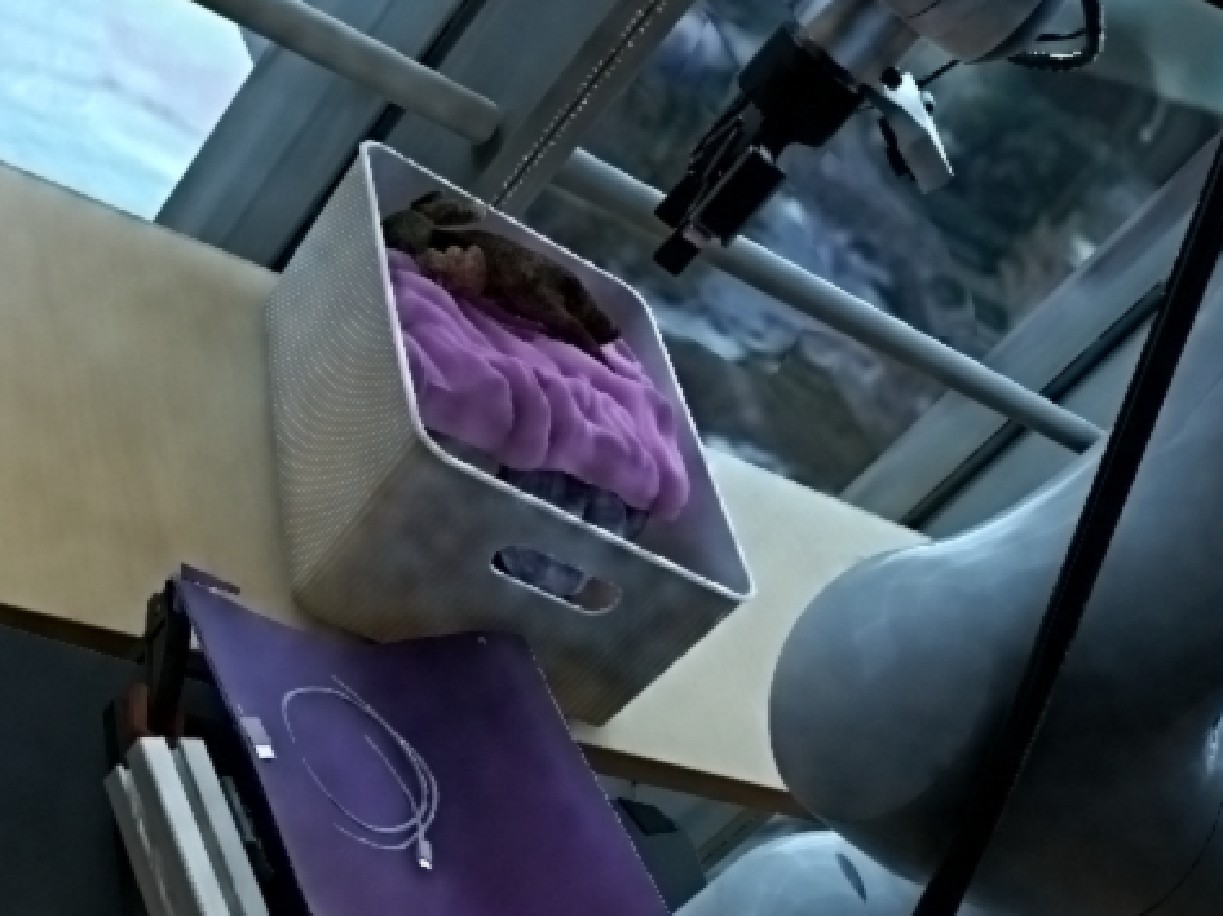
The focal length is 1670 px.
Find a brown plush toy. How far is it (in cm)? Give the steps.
Position in the image: (549, 301)
Opposite edges: (408, 208), (603, 346)
Apparent size = √((603 − 408)² + (346 − 208)²) = 239 px
Actual size ≈ 18.0 cm
Distance from the camera = focal length × actual size / apparent size = 1670 × 18.0 / 239 = 125.8 cm
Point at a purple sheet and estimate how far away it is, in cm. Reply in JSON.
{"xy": [572, 860], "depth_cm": 96.7}
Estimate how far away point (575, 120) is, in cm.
140.5
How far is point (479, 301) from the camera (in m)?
1.271
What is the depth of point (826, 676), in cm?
52.3
